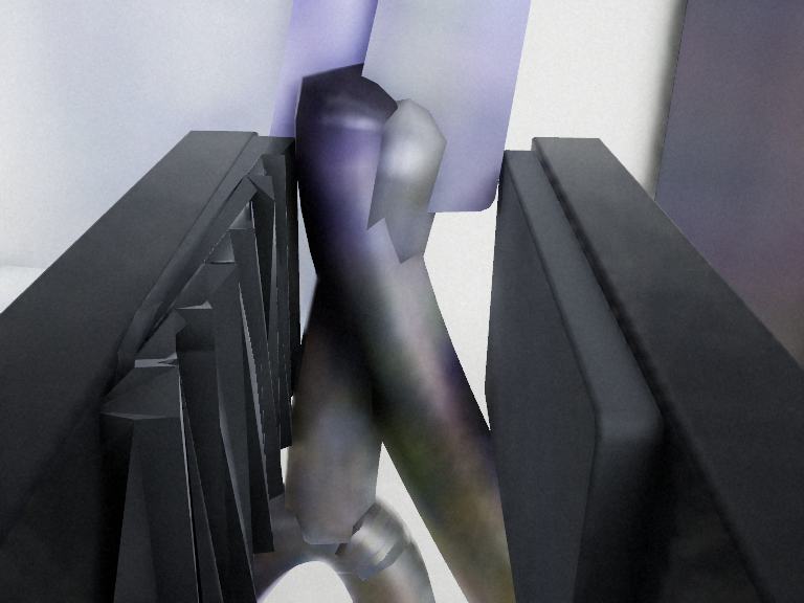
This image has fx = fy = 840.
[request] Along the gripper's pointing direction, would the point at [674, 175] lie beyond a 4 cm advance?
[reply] yes
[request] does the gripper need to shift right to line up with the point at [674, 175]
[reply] yes
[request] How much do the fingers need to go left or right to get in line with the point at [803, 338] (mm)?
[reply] right 85
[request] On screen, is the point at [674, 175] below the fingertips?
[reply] no
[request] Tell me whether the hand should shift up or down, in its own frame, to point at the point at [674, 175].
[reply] down
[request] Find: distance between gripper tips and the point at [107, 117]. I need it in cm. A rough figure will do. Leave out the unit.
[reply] 11
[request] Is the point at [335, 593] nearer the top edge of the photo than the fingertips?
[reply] no
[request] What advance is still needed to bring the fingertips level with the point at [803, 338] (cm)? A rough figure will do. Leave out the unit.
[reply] 8
